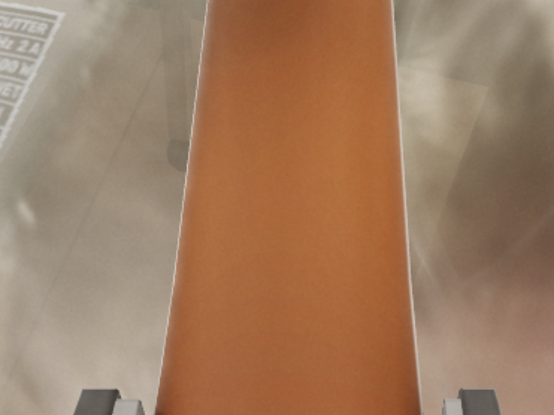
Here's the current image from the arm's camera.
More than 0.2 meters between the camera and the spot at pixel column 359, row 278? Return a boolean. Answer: False
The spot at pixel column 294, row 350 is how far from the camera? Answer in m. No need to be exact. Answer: 0.11 meters.
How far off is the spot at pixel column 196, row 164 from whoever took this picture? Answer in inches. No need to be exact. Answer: 5 inches.
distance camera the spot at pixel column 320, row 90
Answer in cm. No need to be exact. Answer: 13 centimeters.
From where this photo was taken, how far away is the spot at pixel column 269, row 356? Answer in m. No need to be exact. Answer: 0.11 meters.
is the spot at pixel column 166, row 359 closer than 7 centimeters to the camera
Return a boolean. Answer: False
